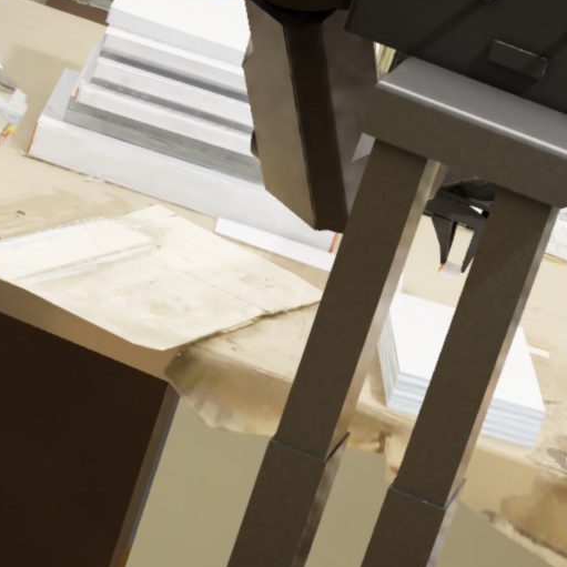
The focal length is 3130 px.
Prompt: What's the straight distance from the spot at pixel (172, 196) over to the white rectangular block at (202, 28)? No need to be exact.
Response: Roughly 0.2 m.

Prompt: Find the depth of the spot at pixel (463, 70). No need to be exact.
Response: Estimated at 2.3 m.

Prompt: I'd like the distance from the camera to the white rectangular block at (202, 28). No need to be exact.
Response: It's 3.2 m away.

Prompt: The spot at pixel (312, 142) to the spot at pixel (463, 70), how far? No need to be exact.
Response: About 0.3 m.

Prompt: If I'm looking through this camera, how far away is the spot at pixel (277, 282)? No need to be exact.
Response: Its depth is about 3.0 m.

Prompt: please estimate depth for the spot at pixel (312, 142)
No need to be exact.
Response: It's roughly 2.5 m from the lens.

